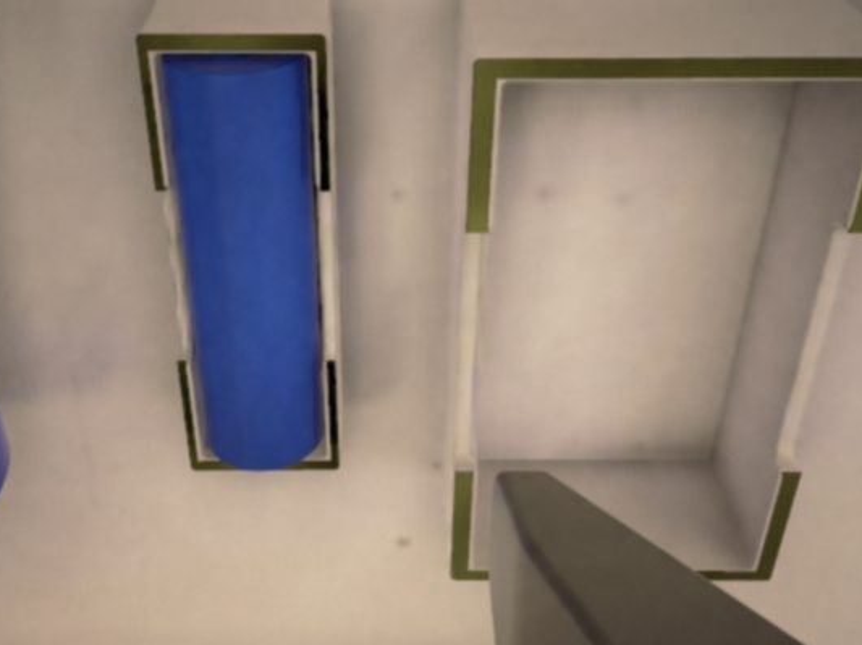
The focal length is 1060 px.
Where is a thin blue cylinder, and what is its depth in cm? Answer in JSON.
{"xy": [245, 393], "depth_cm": 12.0}
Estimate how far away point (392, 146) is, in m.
0.12
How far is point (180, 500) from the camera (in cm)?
14.9
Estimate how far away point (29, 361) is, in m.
0.14
